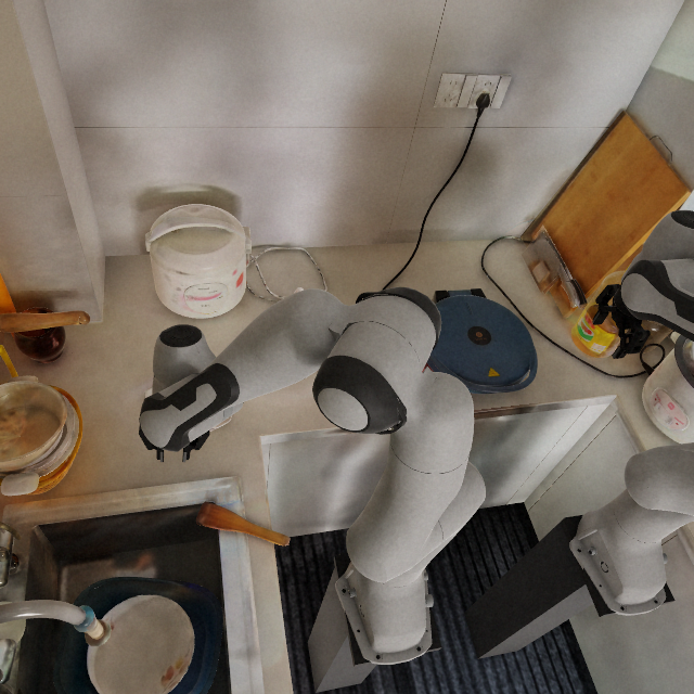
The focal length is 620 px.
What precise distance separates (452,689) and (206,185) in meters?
1.632

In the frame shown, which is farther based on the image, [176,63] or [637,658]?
[637,658]

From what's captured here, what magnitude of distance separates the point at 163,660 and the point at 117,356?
685mm

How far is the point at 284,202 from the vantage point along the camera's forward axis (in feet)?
5.437

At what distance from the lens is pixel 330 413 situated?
0.726m

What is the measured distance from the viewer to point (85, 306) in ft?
4.903

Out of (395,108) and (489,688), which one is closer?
(395,108)

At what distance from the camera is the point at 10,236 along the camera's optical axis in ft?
4.232

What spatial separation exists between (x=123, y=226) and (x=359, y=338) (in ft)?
3.628

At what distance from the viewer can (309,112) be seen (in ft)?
4.780

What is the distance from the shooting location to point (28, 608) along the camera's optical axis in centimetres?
79.3

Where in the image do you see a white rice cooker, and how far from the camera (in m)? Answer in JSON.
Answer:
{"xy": [192, 242], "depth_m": 1.462}

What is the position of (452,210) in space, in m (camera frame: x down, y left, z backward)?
(-0.398, -0.309, -1.807)

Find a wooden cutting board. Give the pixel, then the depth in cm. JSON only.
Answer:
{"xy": [609, 195], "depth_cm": 165.2}

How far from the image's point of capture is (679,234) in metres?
1.049

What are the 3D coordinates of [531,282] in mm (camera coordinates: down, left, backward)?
(-192, -551, -1844)

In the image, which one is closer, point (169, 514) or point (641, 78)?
point (169, 514)

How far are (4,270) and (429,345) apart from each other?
104.4cm

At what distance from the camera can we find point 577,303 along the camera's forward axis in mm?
1682
